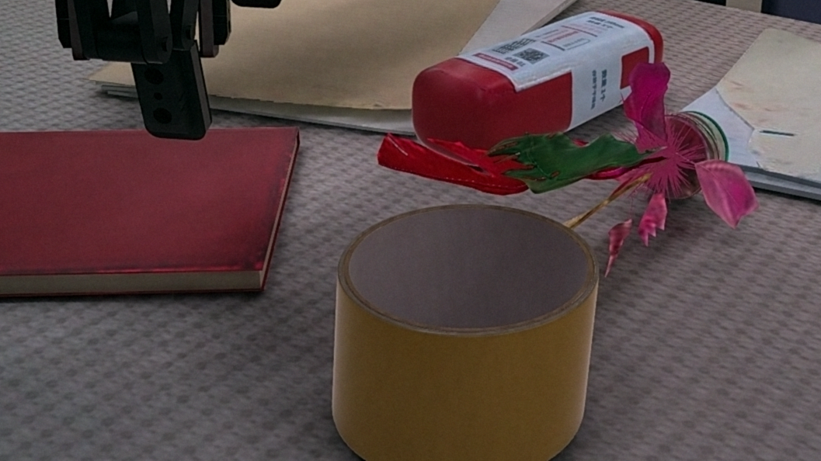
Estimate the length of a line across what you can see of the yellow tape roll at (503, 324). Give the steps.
Real size ≈ 8.0 cm
Edges: (334, 332), (592, 332)
Apparent size = 592 - 334 = 258 px
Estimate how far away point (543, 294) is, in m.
0.39
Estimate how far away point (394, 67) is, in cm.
65.1
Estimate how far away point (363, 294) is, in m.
0.38
